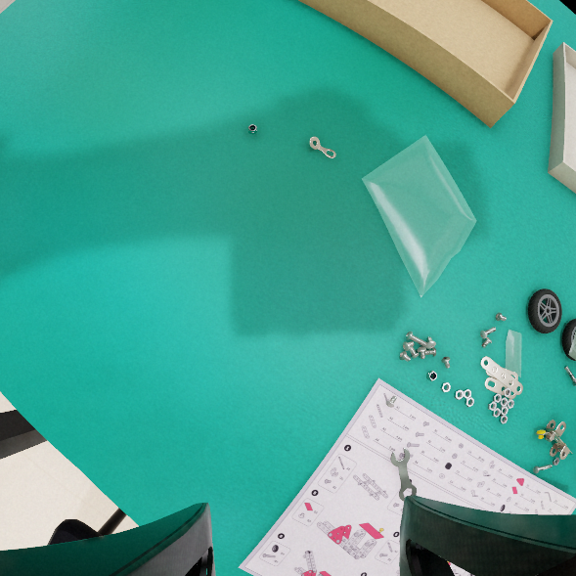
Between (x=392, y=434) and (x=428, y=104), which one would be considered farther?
(x=428, y=104)

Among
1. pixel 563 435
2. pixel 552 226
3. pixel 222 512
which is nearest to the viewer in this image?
pixel 222 512

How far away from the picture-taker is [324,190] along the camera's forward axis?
0.873 feet

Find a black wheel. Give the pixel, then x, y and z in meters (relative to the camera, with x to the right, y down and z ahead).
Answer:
(536, 320), at (0.194, 0.028, 0.255)

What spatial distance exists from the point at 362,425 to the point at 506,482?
0.14m

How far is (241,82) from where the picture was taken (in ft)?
0.90

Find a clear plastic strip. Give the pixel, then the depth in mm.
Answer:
(510, 354), 257 mm

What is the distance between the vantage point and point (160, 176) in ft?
0.84

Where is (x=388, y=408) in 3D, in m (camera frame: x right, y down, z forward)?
(0.068, 0.082, 0.244)

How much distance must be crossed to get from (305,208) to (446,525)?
229 millimetres

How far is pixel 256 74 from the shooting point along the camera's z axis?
0.28 m

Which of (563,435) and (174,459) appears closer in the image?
(174,459)

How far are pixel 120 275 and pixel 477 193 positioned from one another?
0.28 metres

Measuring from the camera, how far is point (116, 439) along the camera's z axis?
0.745ft

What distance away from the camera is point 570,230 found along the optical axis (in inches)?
11.14

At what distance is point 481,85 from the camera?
10.15 inches

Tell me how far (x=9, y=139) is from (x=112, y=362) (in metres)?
0.22

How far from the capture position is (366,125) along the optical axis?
278 millimetres

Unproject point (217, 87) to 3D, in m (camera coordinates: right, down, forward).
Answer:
(-0.056, -0.160, 0.273)
